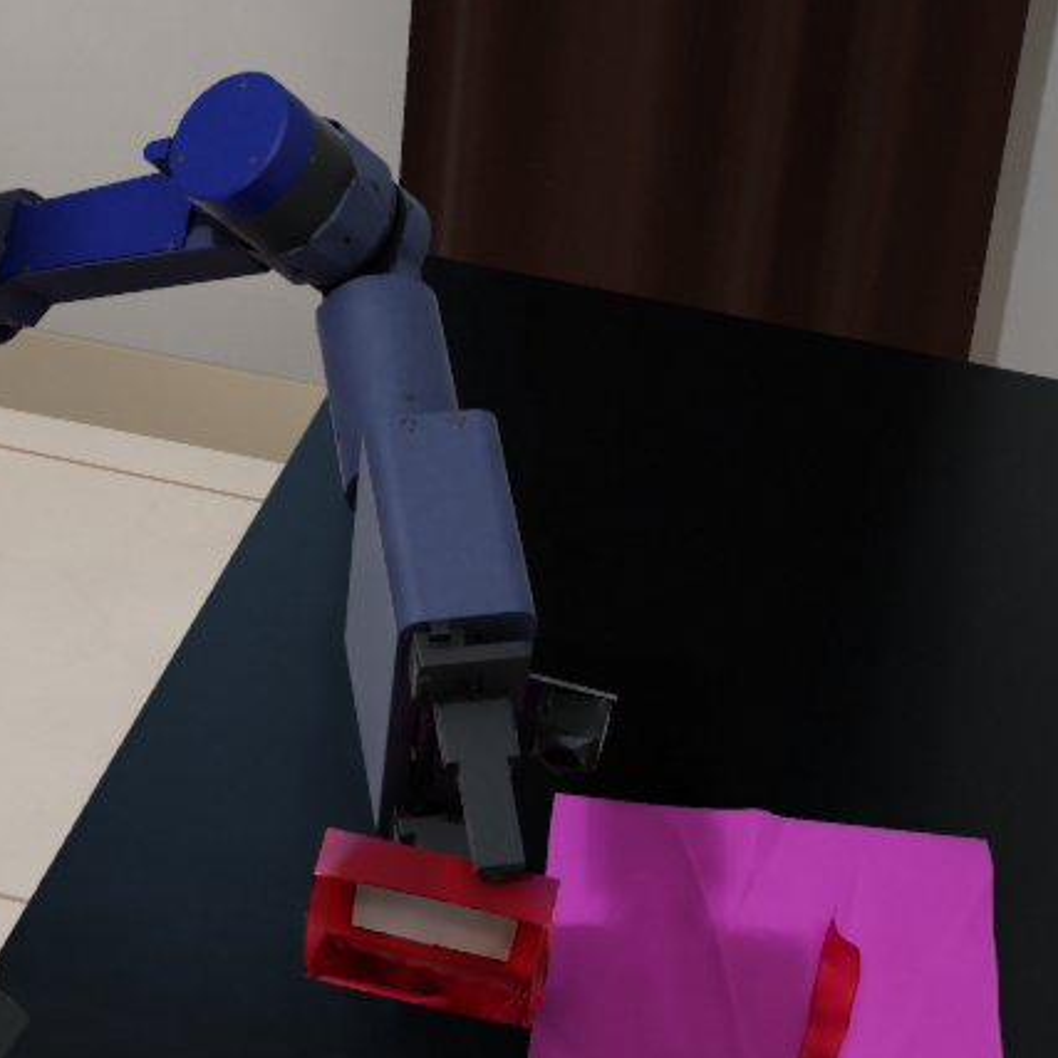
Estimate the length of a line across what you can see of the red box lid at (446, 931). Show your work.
Physical size ≈ 8.3 cm
Edge pixels: (307, 900), (549, 955)
Apparent size = sqrt((549 - 307)^2 + (955 - 900)^2) = 248 px
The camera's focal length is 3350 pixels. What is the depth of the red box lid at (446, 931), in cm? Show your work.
Depth = focal length * physical size / apparent size = 3350 * 8.3 / 248 = 112.1 cm
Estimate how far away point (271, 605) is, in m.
1.61
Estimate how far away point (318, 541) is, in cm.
166.5
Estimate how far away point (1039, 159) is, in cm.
279.6
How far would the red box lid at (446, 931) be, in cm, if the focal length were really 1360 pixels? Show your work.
Depth = focal length * physical size / apparent size = 1360 * 8.3 / 248 = 45.5 cm
